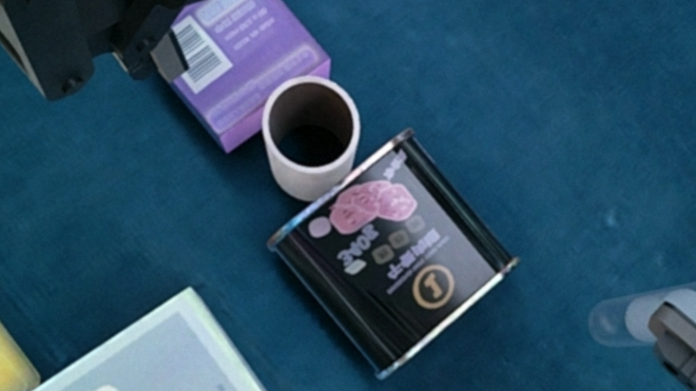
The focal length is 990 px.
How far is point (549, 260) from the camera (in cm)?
57.1
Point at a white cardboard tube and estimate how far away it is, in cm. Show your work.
Location: (296, 179)
Opposite edges: (264, 138), (358, 138)
Apparent size = 358 - 264 = 94 px
Real size ≈ 4.3 cm
Distance = focal length * real size / apparent size = 990 * 4.3 / 94 = 45.3 cm
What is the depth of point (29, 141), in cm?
52.9
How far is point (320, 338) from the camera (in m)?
0.544
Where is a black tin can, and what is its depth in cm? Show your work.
Location: (365, 237)
Opposite edges: (336, 183), (451, 322)
Apparent size = sqrt((451 - 336)^2 + (322 - 183)^2) = 180 px
Real size ≈ 9.2 cm
Distance = focal length * real size / apparent size = 990 * 9.2 / 180 = 50.6 cm
